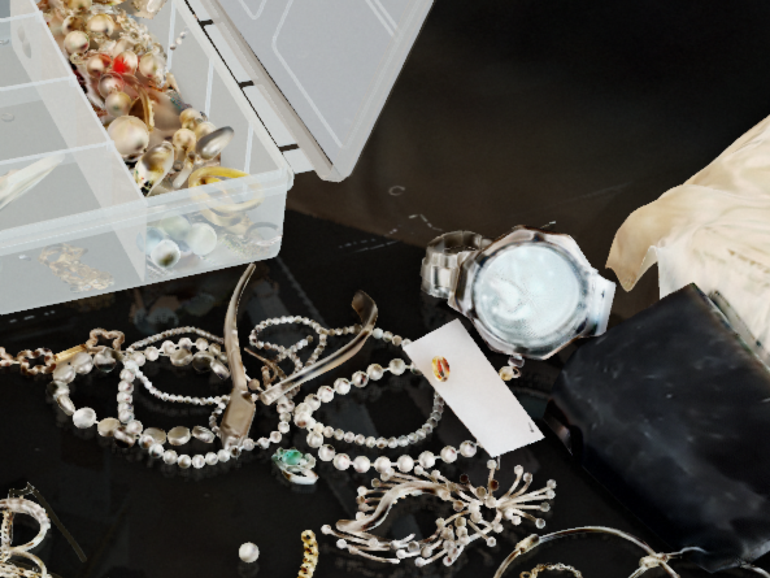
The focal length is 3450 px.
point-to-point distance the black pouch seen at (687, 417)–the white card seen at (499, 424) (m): 0.07
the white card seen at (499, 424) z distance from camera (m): 1.29
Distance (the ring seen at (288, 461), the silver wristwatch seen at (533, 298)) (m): 0.12
